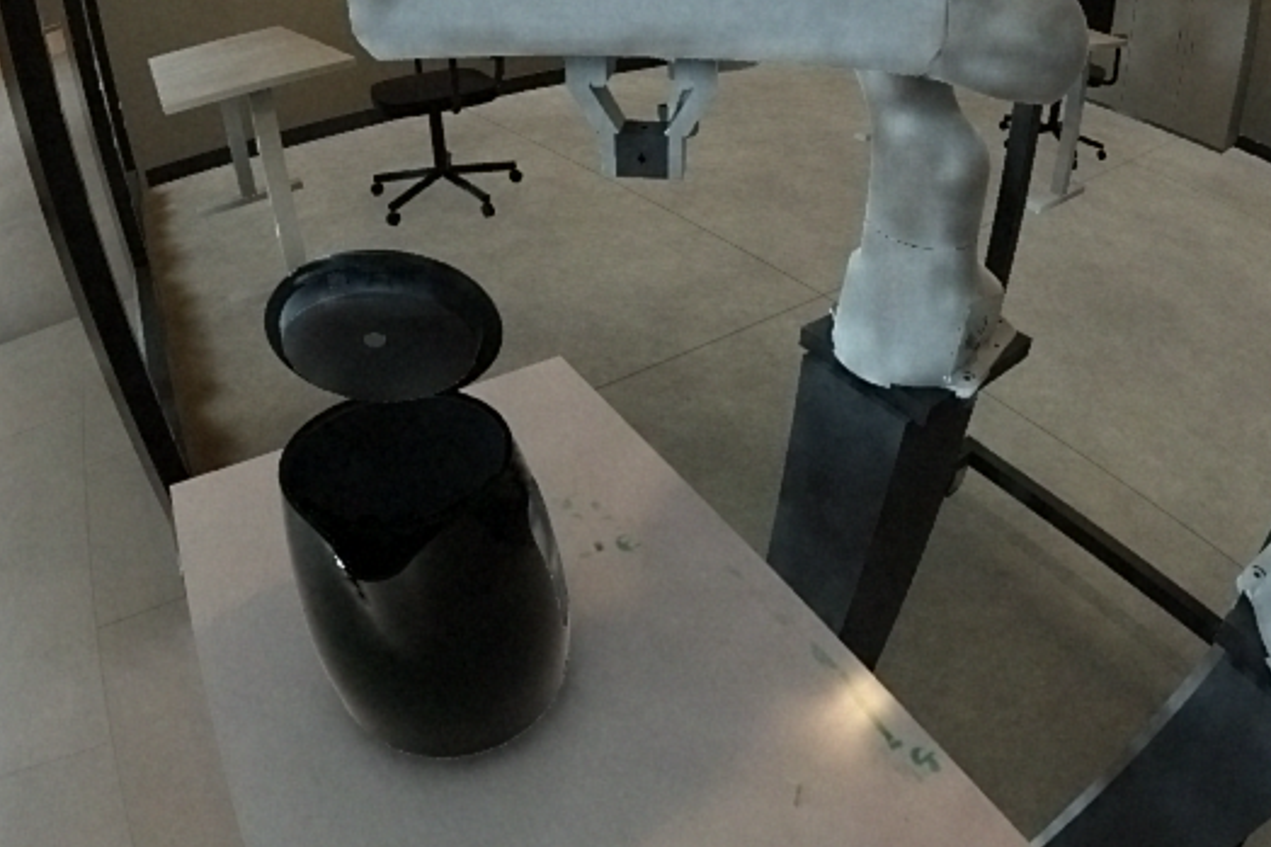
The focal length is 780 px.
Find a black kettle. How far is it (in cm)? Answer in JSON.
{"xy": [401, 484], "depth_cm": 49.0}
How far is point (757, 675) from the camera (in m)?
0.459
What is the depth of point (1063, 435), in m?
1.629
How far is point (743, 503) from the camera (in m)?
1.587
